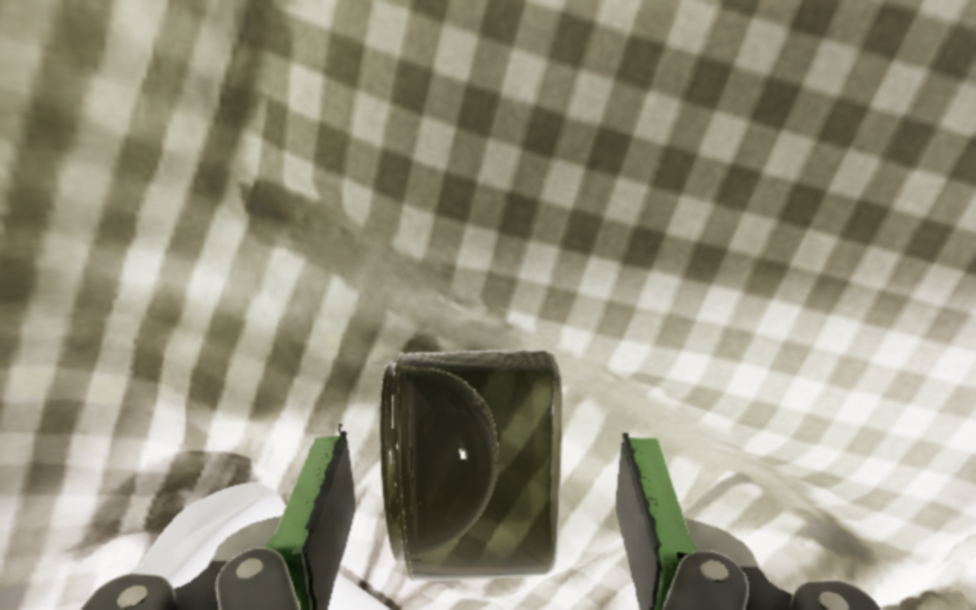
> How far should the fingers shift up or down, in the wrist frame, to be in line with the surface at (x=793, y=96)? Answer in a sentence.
Jog 9 cm up.
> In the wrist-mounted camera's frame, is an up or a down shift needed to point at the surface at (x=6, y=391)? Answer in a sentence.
Shift up.
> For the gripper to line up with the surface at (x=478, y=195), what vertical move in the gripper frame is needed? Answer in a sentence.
Jog 6 cm up.
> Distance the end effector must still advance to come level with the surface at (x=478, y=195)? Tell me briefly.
Something like 3 cm.
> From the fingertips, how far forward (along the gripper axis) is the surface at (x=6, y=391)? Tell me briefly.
About 1 cm.
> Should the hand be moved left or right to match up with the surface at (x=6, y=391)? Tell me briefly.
left
